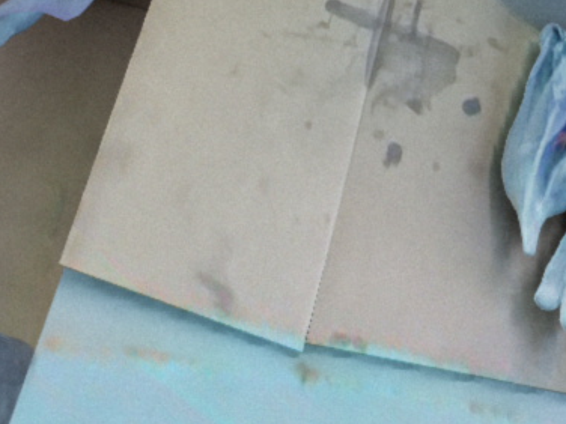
Let me check the distance from the surface at column 133, row 90 to the surface at column 331, row 62. A rough figure will do. Answer: Close to 18 centimetres.
Can you tell me whether the surface at column 83, row 80 or the surface at column 331, row 62 is closer to the camera? Answer: The surface at column 331, row 62 is nearer.
How much depth separates the surface at column 133, row 90 from the surface at column 82, row 163? A rough figure will do. Answer: About 82 centimetres.
Is the surface at column 515, row 0 less than 50 centimetres away from where the picture was taken? Answer: No
what is distance of the surface at column 533, row 115 to the camera
A rough figure will do. Answer: 110 centimetres from the camera.
Could you estimate how far the surface at column 544, row 199 is from the camera? A rough figure will do. Answer: Its depth is about 105 centimetres.
